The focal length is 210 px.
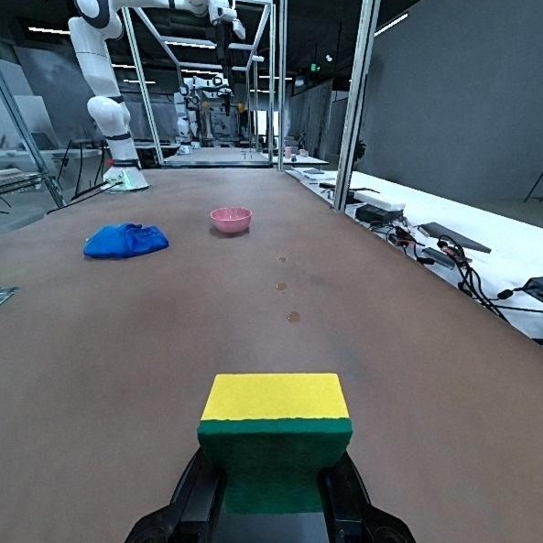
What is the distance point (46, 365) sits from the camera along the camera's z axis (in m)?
0.314

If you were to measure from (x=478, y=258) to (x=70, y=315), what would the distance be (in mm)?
997

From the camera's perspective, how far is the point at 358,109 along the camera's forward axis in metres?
0.736

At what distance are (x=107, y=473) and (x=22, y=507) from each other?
0.064 m

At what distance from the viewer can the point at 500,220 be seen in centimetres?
89.0

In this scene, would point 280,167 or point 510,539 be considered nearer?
point 510,539

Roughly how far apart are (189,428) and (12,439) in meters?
0.186

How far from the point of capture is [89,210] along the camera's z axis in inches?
35.02

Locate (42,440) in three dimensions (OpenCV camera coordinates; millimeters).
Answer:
(-244, 181, 241)

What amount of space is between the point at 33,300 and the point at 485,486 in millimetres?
720

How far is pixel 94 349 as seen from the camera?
1.105 feet

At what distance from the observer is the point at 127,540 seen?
8.1cm

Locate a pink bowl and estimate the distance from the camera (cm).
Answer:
(239, 222), 66.4 cm

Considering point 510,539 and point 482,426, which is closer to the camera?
point 510,539

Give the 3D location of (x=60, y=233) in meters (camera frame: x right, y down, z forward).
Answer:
(-0.657, -0.121, 0.691)

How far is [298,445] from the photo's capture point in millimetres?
97

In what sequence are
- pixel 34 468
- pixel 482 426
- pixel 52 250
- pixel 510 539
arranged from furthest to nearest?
pixel 52 250, pixel 482 426, pixel 34 468, pixel 510 539

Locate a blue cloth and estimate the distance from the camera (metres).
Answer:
(124, 236), 0.573 metres

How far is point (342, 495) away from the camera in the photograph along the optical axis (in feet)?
0.309
